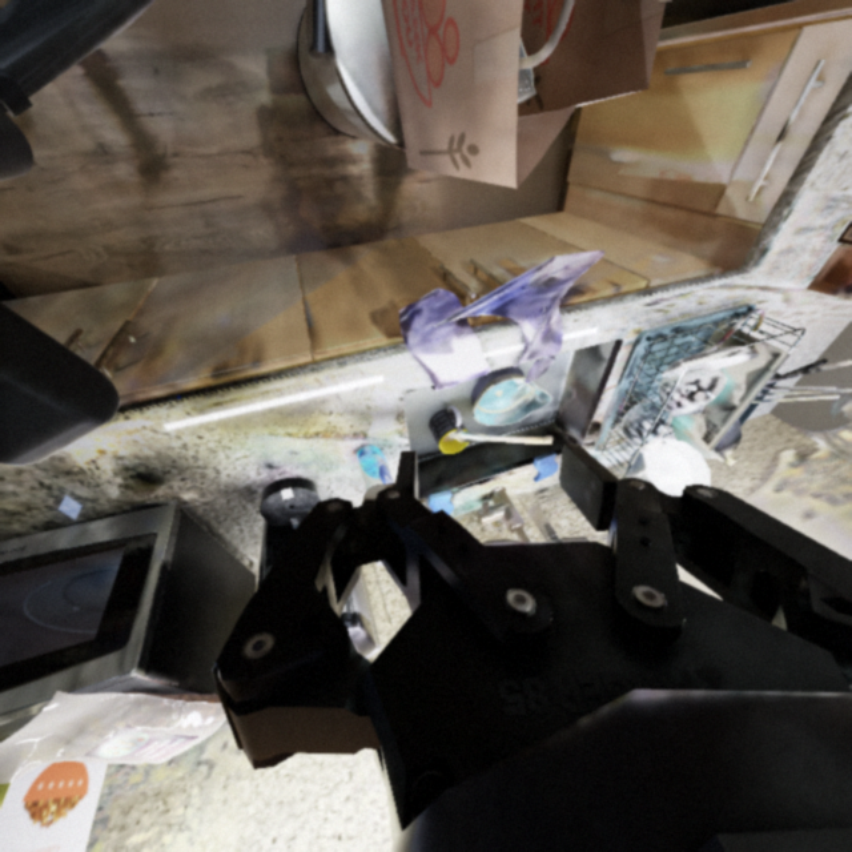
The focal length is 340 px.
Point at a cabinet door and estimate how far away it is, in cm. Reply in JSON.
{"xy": [706, 131], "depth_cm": 77.9}
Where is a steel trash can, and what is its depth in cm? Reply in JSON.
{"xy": [353, 29], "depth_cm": 46.2}
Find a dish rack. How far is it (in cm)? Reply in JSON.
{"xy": [648, 357], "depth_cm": 80.4}
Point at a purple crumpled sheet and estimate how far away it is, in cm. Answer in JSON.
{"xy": [545, 281], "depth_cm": 70.9}
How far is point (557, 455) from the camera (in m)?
0.975
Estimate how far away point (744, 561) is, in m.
0.090
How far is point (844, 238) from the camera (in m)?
0.741
